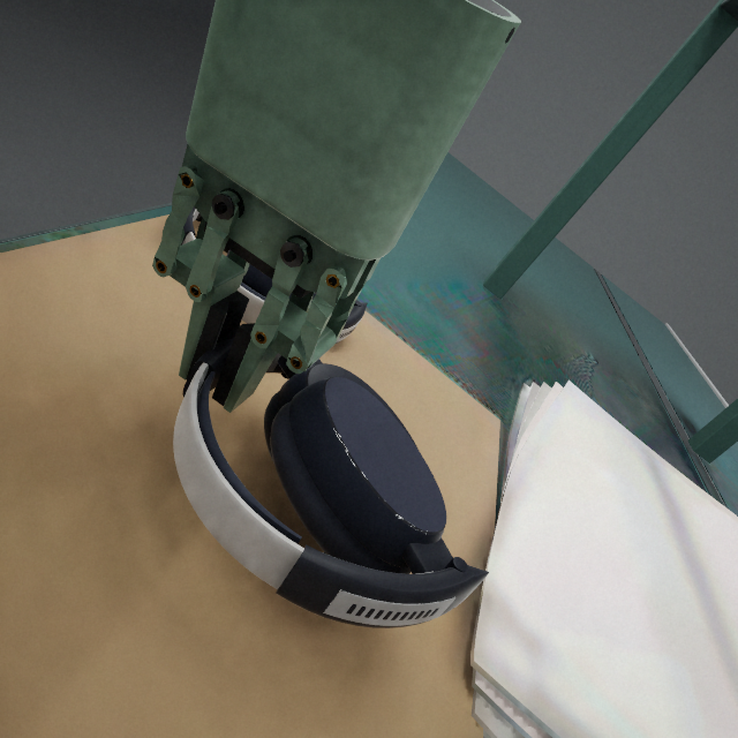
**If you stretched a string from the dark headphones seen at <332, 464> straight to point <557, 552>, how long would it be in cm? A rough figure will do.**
25

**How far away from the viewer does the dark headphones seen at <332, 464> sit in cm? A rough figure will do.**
27

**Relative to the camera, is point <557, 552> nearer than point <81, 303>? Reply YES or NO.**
NO

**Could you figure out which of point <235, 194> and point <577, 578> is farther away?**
point <577, 578>

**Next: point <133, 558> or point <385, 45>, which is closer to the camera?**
point <385, 45>

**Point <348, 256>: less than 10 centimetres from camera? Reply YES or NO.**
NO

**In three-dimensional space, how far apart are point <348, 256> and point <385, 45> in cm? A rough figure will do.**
8

